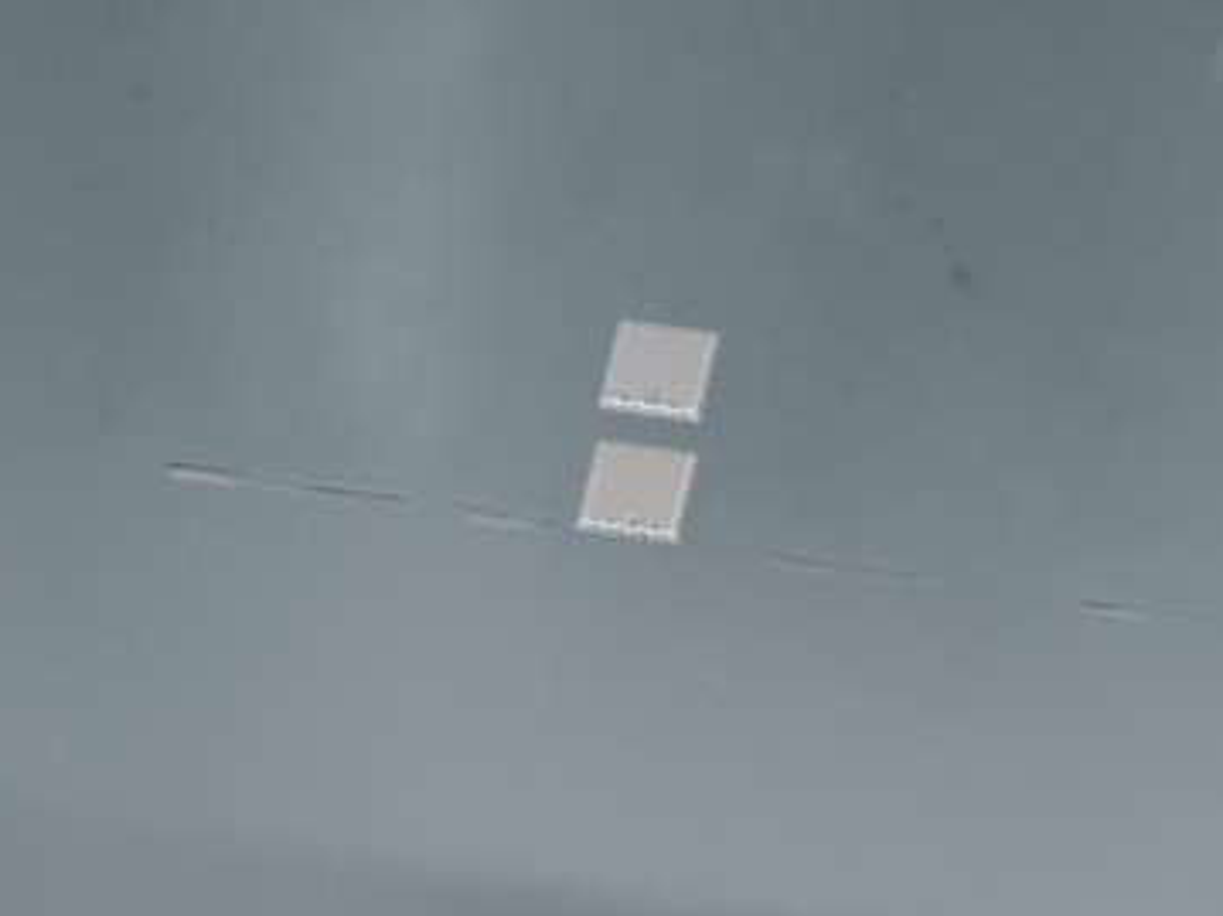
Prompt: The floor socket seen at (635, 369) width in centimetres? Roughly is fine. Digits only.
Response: 10

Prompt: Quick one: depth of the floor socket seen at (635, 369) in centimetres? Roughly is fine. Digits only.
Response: 569

